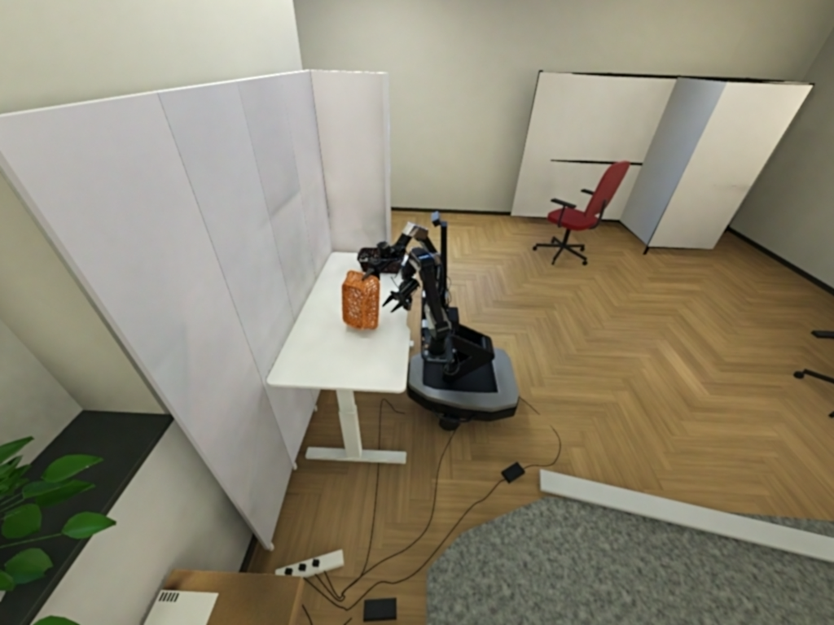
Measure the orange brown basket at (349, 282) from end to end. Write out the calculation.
Physical span ≈ 28.5 cm
Endpoints: (360, 271), (360, 329)
Apparent span = 329 - 271 = 58 px
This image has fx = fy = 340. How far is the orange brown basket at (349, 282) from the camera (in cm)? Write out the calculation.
Distance = focal length * physical span / apparent span = 340 * 28.5 / 58 = 167.1 cm
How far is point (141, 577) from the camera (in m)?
0.958
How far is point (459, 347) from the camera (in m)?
1.991
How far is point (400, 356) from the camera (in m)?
1.615
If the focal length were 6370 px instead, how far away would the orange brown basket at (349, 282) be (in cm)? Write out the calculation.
Distance = focal length * physical span / apparent span = 6370 * 28.5 / 58 = 3130.1 cm
